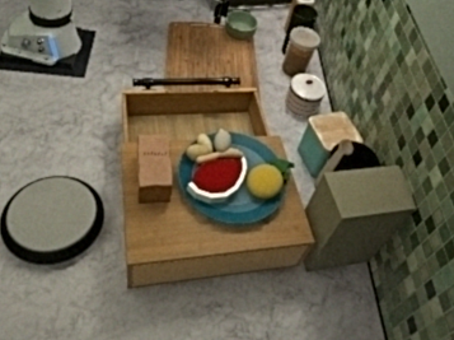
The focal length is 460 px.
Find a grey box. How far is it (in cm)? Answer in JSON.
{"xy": [352, 228], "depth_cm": 96.9}
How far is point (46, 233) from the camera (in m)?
1.005
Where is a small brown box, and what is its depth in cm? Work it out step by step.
Pixel: (150, 176)
Opposite edges: (155, 135), (155, 202)
Size in pixels = 202 - 135 = 67 px
Real size ~ 14.8 cm
Distance = focal length * real size / size in pixels = 460 * 14.8 / 67 = 101.6 cm
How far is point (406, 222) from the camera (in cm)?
99.8
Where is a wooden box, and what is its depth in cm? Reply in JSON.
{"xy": [196, 238], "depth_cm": 97.5}
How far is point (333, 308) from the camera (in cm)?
106.4
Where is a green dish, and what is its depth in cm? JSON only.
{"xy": [246, 26], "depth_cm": 167.2}
